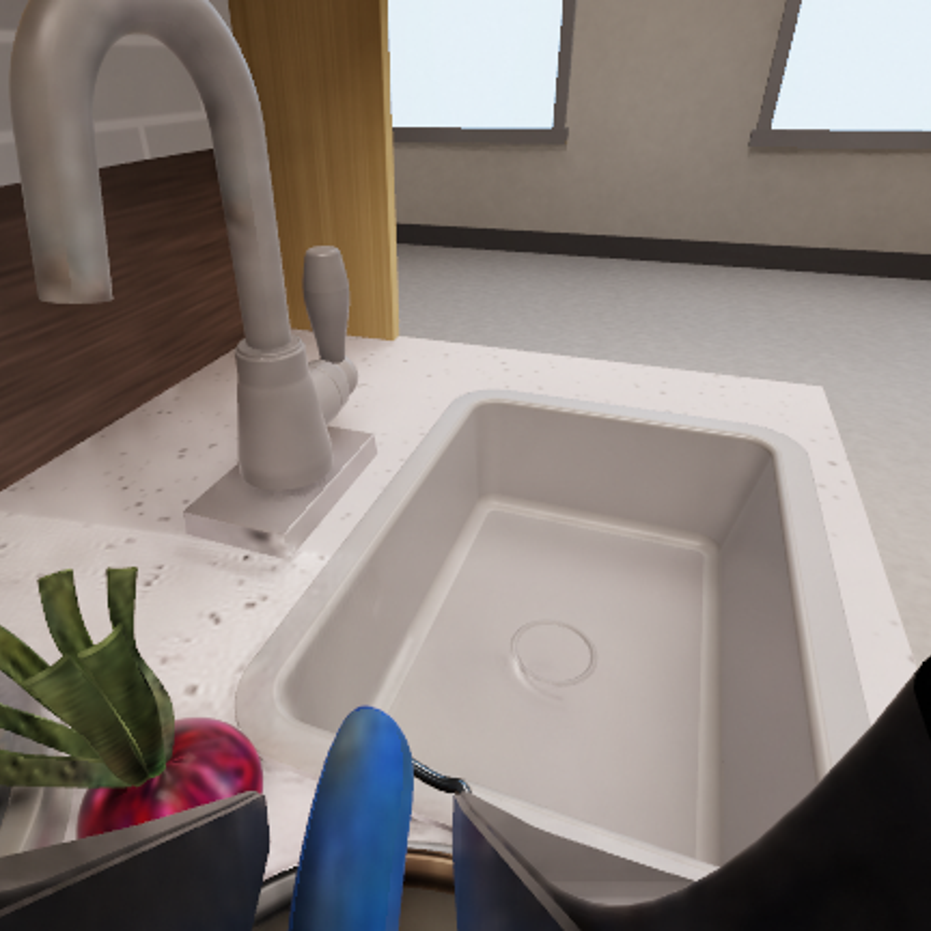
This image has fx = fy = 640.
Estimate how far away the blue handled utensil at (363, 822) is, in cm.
11.3
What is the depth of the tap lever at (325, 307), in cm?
30.3
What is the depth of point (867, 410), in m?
1.639
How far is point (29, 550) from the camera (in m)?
0.272
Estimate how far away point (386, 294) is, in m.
0.452
